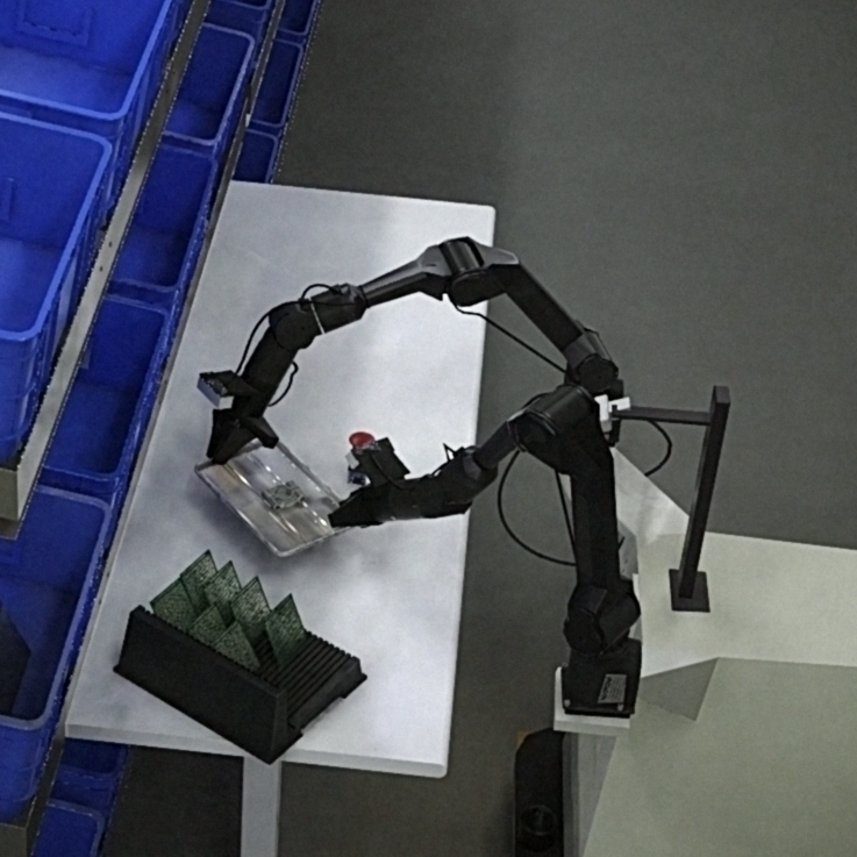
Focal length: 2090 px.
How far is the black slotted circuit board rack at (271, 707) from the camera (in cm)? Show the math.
Physical size: about 27.6 cm
Edge pixels: (137, 605), (319, 715)
Apparent size = sqrt((319 - 137)^2 + (715 - 605)^2) = 213 px
Depth = focal length * physical size / apparent size = 2090 * 27.6 / 213 = 270.8 cm
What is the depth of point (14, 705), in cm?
265.9
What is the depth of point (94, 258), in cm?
253.6
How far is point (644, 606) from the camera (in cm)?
301.2
